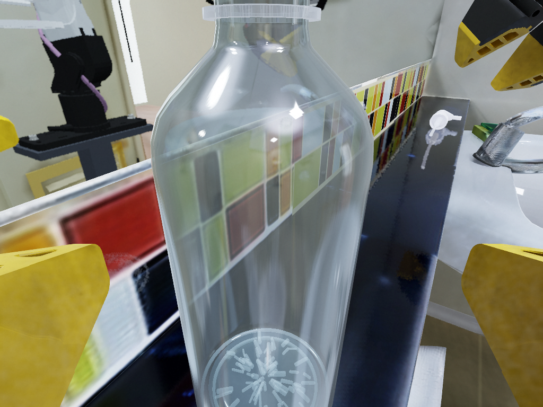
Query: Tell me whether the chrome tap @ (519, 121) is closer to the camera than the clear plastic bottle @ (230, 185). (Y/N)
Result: N
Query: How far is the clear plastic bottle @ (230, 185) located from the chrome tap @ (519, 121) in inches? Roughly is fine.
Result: 27 inches
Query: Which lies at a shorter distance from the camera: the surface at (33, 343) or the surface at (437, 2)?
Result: The surface at (33, 343)
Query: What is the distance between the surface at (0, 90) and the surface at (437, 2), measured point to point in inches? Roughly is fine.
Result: 36 inches
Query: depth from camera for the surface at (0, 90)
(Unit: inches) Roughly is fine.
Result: 3 inches
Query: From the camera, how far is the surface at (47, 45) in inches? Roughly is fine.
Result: 4 inches
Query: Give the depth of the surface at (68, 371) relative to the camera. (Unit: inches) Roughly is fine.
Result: 3 inches
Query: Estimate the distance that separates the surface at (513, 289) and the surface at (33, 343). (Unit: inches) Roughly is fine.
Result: 4 inches
